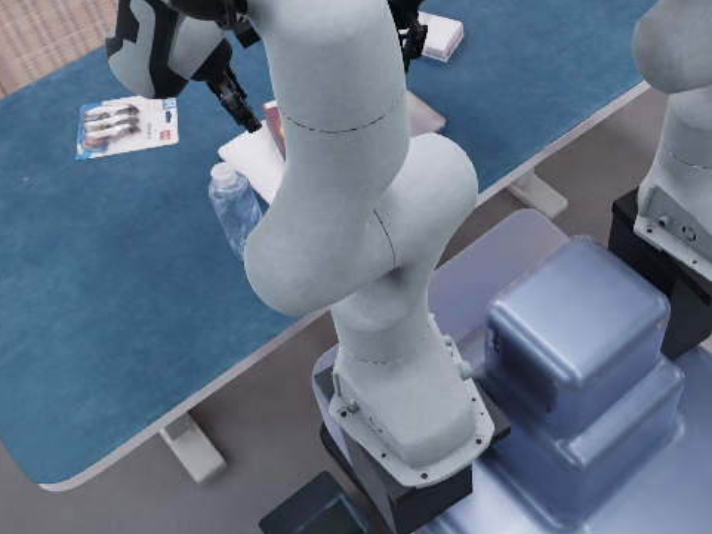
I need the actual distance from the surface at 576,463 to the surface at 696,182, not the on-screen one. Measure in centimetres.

Approx. 42 cm

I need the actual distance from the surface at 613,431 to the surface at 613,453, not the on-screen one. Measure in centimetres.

Approx. 4 cm

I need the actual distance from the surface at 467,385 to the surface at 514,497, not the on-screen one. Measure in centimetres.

Approx. 37 cm

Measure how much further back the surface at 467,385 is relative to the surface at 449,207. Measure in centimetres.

Approx. 27 cm

